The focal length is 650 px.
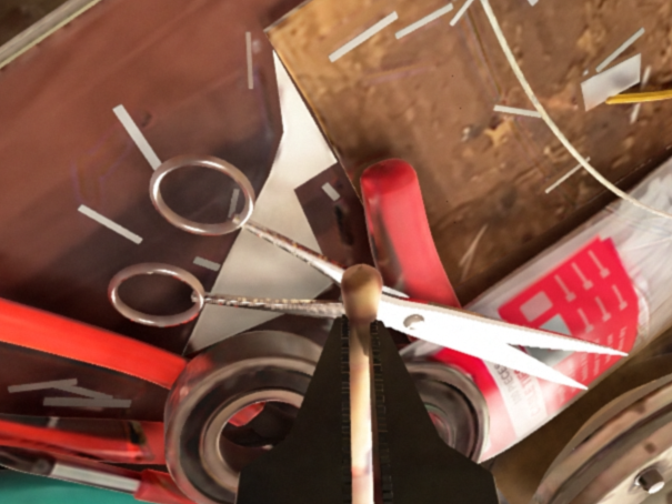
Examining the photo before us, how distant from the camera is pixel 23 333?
17.7 centimetres

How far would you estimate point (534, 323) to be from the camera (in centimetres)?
23.7

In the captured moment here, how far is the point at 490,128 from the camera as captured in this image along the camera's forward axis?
0.662 ft

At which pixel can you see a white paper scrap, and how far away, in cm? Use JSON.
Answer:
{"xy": [271, 211], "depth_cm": 19.5}

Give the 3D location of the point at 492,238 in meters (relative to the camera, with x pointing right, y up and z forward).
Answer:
(0.055, 0.005, 0.230)

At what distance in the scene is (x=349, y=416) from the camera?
0.084 meters

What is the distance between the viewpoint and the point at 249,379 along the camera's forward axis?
0.196m

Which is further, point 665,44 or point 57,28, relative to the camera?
point 665,44

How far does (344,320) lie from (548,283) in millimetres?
147

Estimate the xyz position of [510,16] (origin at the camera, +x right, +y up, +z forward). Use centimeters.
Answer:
(4.9, 6.6, 18.2)

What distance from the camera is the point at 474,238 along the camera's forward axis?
0.227m

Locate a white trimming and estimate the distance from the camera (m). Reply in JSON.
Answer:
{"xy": [132, 128], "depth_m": 0.167}

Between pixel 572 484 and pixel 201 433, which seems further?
pixel 572 484

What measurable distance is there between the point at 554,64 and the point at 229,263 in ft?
0.379

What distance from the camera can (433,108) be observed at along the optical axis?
19.1 centimetres

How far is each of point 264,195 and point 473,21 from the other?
2.99 inches

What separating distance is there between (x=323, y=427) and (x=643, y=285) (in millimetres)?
198

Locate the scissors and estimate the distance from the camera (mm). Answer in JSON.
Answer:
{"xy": [402, 306], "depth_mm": 208}

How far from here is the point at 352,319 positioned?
104 millimetres

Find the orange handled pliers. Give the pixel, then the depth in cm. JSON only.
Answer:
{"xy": [93, 341], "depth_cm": 18.9}

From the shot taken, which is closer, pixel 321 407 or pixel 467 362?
pixel 321 407
